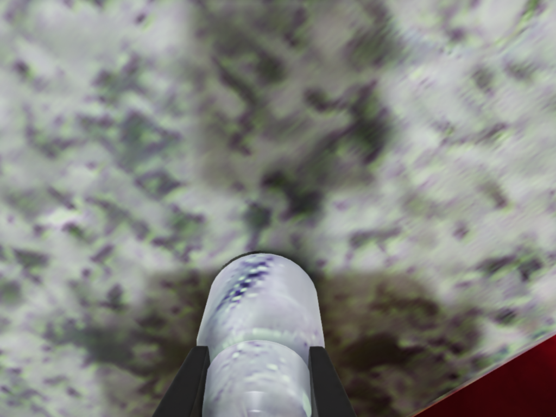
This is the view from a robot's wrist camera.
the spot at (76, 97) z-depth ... 13 cm
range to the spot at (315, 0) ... 12 cm
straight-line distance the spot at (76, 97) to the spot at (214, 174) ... 4 cm
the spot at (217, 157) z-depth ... 13 cm
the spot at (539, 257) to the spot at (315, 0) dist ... 8 cm
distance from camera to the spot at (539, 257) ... 14 cm
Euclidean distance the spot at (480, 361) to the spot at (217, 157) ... 9 cm
